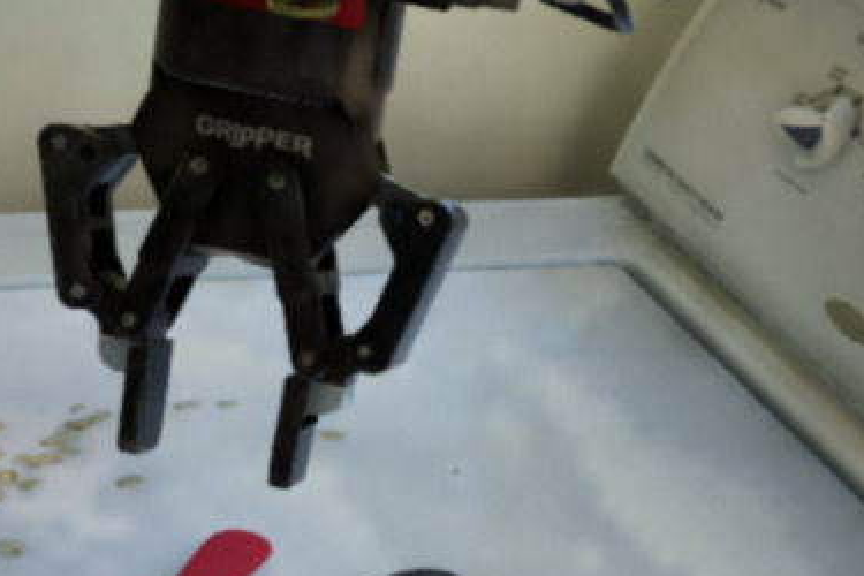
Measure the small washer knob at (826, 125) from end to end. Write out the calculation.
Actual size ≈ 3.7 cm
Edge pixels: (785, 146), (852, 113)
Size in pixels = √((852 - 785)² + (146 - 113)²) = 75 px
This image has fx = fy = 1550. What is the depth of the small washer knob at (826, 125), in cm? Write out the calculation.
Distance = focal length × actual size / size in pixels = 1550 × 3.7 / 75 = 76.5 cm
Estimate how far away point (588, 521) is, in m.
0.62
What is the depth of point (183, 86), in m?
0.49
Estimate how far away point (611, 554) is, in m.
0.60
